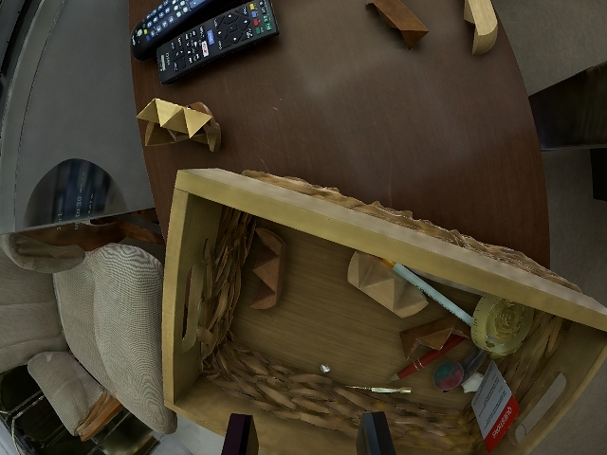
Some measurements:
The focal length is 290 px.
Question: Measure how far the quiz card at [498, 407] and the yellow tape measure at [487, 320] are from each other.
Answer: Looks like 88 mm.

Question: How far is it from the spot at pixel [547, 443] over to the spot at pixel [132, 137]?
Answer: The distance is about 2026 mm.

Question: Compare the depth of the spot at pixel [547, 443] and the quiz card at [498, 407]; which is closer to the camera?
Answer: Going with the quiz card at [498, 407].

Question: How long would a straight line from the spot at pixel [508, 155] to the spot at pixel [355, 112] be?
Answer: roughly 142 mm

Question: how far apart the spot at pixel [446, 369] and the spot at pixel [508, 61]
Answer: Around 290 mm.

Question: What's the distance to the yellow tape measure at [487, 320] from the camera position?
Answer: Maybe 190 mm.

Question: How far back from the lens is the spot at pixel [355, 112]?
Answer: Maybe 226 mm.

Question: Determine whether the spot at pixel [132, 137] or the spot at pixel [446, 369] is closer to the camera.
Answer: It's the spot at pixel [446, 369].

